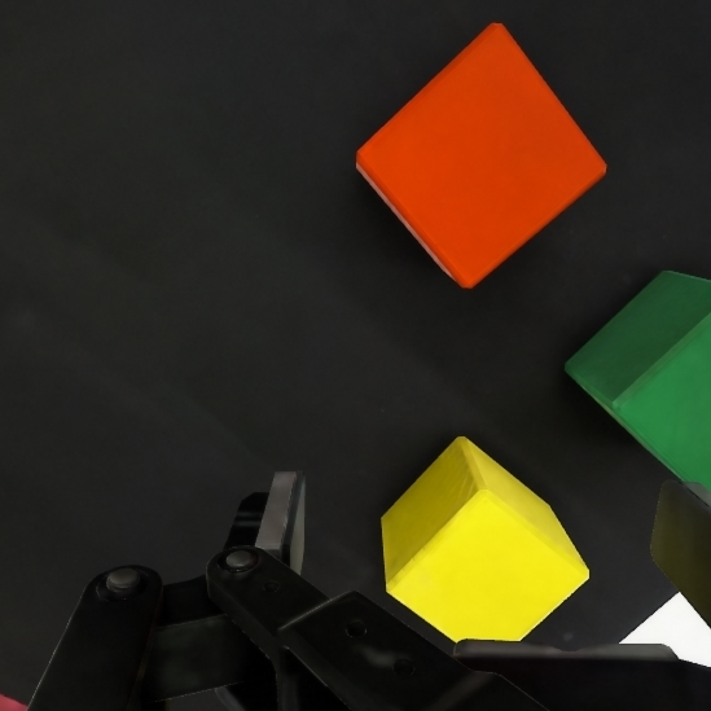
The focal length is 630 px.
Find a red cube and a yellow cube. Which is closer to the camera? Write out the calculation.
Red cube: at (500, 143), depth: about 16.8 cm
Yellow cube: at (474, 564), depth: about 20.7 cm
Comparison: 16.8 < 20.7
Answer: red cube
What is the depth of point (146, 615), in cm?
9.4
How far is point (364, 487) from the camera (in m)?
0.26
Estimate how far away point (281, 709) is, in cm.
9.3
